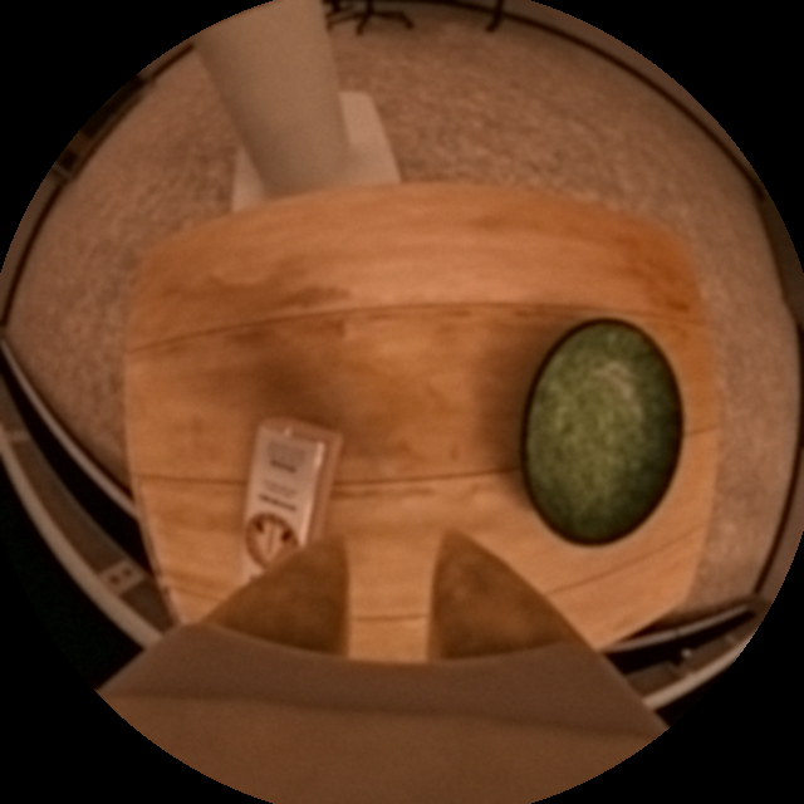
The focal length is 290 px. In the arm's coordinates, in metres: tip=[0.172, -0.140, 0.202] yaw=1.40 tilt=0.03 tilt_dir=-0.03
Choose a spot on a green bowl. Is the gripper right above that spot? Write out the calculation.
Green bowl: at (584, 449)
Spot straight below the gripper: (396, 491)
Gap right in the image ≈ 0.179 m
Gap up in the image ≈ 0.032 m
Image right, in the arm's axes = (cos(yaw), sin(yaw)) = (cos(1.40), sin(1.40)) = (0.170, 0.985)
Image up, in the arm's axes = (-sin(yaw), cos(yaw)) = (-0.985, 0.170)
Move = gap right × image right + gap up × image up = 0.179 × (0.170, 0.985) + 0.032 × (-0.985, 0.170) = (-0.001, 0.182) m
Goal = tip + move = (0.172, -0.140) + (-0.001, 0.182) = (0.171, 0.042) m
Length of the move = √((-0.001)² + 0.182²) = 0.182 m
Lined up (within 0.02 m)? 0.182 ≥ 0.02, so no
